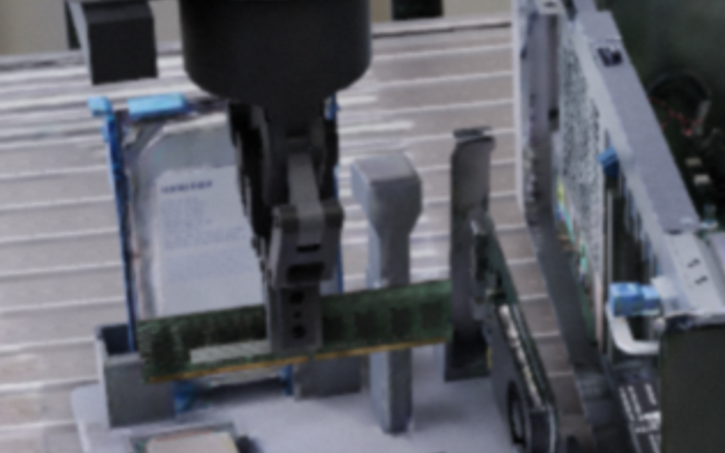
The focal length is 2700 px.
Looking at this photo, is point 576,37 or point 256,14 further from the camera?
point 576,37

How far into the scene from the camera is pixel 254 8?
101.7 cm

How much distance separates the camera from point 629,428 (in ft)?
4.055

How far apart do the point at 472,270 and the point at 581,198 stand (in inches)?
2.91

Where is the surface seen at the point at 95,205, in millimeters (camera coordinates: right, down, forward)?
(-151, -12, 1525)

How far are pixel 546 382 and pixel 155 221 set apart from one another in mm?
204

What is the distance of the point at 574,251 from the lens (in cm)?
138.0

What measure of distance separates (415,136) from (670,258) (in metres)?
0.514

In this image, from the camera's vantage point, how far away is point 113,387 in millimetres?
1282

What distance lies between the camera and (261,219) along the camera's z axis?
107.9 cm

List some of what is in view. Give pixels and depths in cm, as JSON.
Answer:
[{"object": "circuit card", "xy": [484, 260], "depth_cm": 128.3}, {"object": "ram stick", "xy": [215, 336], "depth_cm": 111.9}]

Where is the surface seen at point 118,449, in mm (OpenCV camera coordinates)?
(-116, 106, 1275)

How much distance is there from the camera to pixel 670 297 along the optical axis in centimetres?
106.0

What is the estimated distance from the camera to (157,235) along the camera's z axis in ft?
4.121

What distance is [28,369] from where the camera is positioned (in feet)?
4.454

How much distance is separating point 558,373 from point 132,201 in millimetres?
235

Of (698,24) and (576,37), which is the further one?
(698,24)
